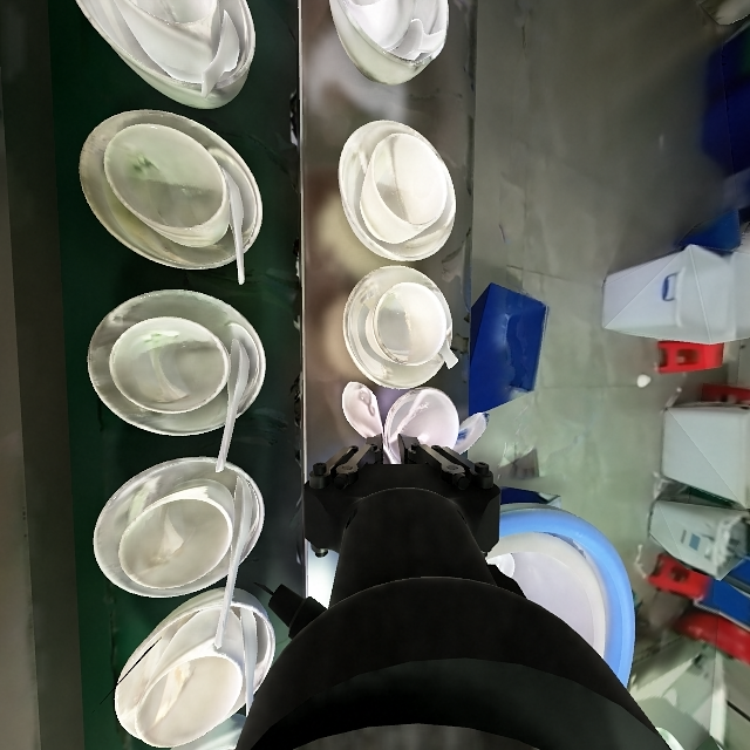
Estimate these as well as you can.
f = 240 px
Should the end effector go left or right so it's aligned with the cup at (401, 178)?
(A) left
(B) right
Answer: B
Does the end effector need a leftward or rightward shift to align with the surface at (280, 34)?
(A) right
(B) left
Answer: B
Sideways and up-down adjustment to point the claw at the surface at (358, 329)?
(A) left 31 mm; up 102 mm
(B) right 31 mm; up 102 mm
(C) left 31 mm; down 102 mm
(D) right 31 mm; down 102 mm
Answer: A
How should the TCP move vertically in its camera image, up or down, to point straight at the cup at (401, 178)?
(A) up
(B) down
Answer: A
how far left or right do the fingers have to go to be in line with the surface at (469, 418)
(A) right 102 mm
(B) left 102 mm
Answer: A
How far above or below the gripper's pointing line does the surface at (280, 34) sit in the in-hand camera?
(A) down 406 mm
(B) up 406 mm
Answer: B
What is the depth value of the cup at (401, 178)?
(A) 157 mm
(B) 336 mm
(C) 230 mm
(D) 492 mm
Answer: C
